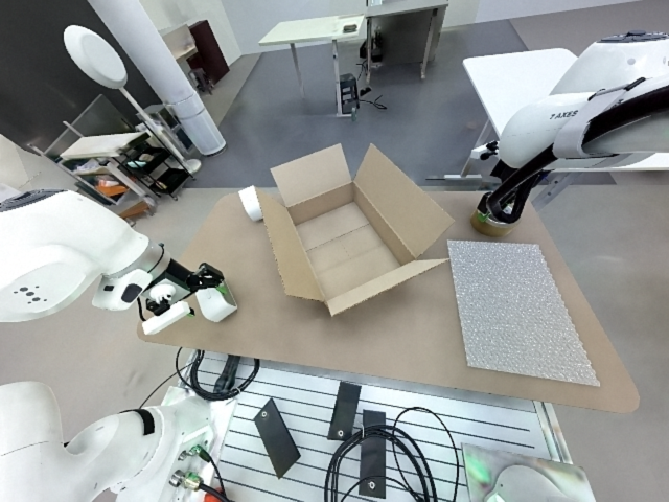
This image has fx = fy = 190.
distance camera the brown cardboard box at (356, 257)
Reply in plain English. -> Depth: 60.3 centimeters.
Which one is less deep in the scene, the surface at (405, 154) or the bubble wrap at (521, 328)? Reply in plain English. -> It's the bubble wrap at (521, 328).
The surface at (512, 443) is how far from the camera? Reply in plain English. -> I'd say 45.8 centimeters.
which is nearer, the surface at (587, 69) or the surface at (651, 158)
Reply in plain English. -> The surface at (587, 69) is in front.
Report the depth value at the surface at (389, 186). Reply in plain English. -> Roughly 52.2 centimeters from the viewpoint.
Give an estimate of the distance between the bubble wrap at (521, 328) and the brown cardboard box at (356, 257). Reply in plain English. -> About 42.9 centimeters, straight-line.
Tell me the distance from the viewpoint to the surface at (505, 400). Reply in plain English. -> Looks like 50.1 centimeters.
